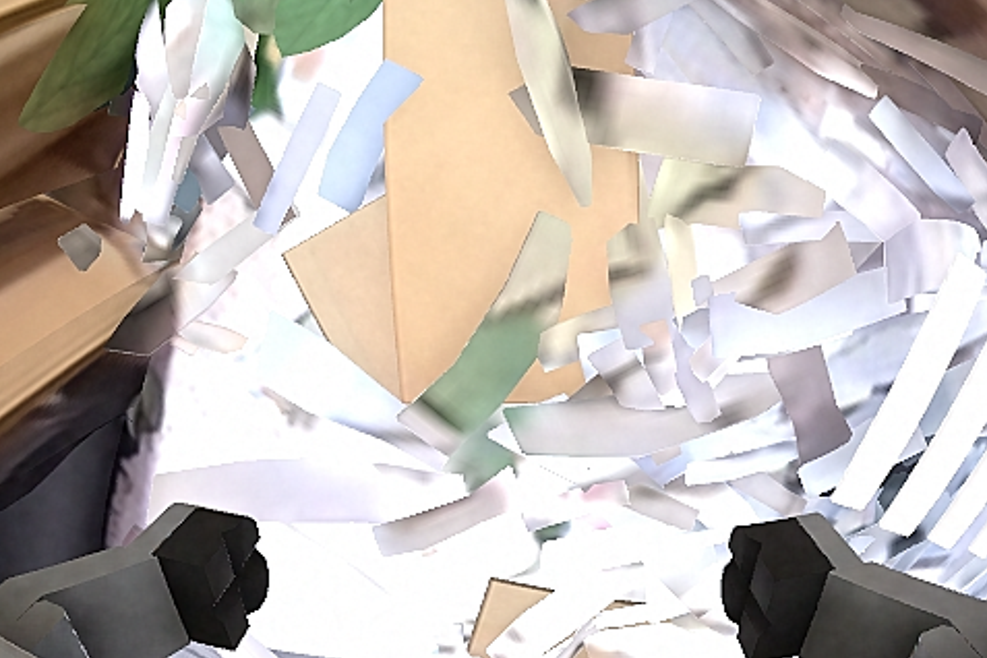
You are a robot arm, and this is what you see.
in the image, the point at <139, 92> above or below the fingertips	above
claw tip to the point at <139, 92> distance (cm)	16
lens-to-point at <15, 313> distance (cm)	11
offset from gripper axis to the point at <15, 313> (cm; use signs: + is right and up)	-14, +3
